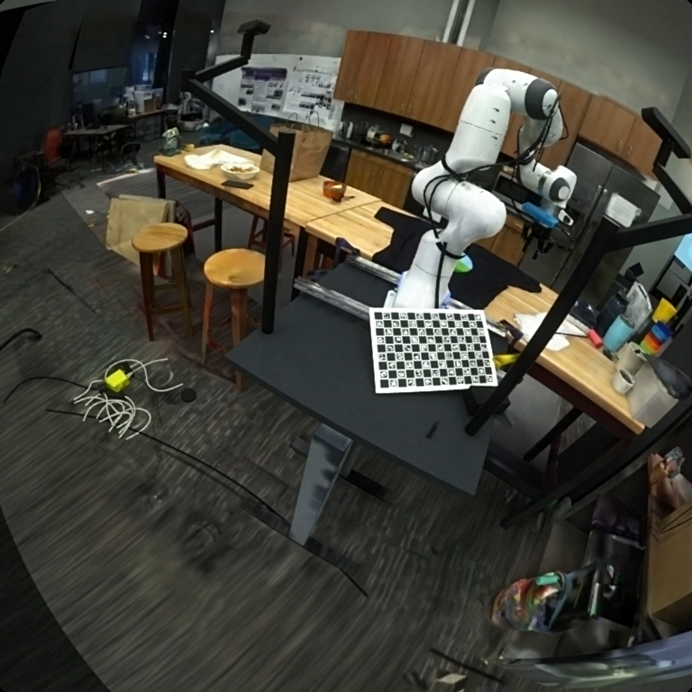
> Tell me by how much point (679, 359) is farther from the camera than the grey dustpan located at (668, 376). In cm, please. Use a full sentence.
Subtracting the depth of the grey dustpan located at (668, 376) from that of point (679, 359) gives 30.0 centimeters.
> Check whether the stool located at (163, 239) lies at a greater depth than the white carton located at (648, 400). True or false?
true
> Which object lies further away from the lens, point (431, 267) or point (419, 593)? Use a full sentence.
Of point (431, 267) and point (419, 593), the more remote from the camera is point (419, 593).
> Which would the camera see as farther away: point (359, 225) or the marker board located at (428, 335)? Use a full sentence.
Given point (359, 225) and the marker board located at (428, 335), the farther one from the lens is point (359, 225).
> Who's farther from the camera here, point (387, 639) or point (444, 492)? Use a full sentence.
Between point (387, 639) and point (444, 492), the greater distance from the camera belongs to point (444, 492).
> What's the distance from my viewpoint to point (520, 281) (cm)? Use a full sentence.
The camera is separated from point (520, 281) by 132.8 centimeters.
